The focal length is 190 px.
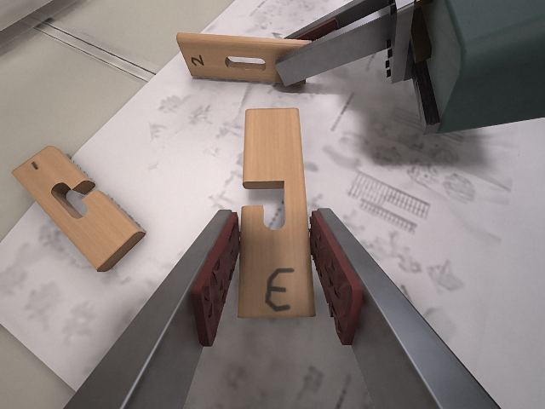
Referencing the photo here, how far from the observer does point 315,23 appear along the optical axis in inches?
4.81

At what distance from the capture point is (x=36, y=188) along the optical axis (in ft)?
0.369

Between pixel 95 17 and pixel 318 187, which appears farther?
pixel 95 17

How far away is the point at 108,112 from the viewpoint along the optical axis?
0.146m

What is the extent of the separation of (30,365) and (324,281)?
0.153 meters

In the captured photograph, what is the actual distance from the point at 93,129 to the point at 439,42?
0.215 meters

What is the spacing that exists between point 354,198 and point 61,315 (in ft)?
0.579

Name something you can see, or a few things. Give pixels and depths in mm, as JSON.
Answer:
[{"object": "flat notched wood board", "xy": [272, 268], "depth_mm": 69}]

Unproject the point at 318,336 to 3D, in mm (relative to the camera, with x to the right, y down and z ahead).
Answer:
(23, 67, 95)

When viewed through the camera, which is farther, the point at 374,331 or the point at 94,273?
the point at 94,273

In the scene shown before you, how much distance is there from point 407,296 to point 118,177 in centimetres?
19.0

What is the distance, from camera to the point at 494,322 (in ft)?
0.316

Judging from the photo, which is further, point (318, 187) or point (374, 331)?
point (318, 187)

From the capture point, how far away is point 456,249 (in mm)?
108

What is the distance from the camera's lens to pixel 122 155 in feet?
0.427

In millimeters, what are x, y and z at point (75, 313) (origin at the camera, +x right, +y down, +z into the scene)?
(-104, 58, 98)

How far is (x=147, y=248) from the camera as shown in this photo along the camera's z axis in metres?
0.109

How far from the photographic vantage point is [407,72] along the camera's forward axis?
10.5 centimetres
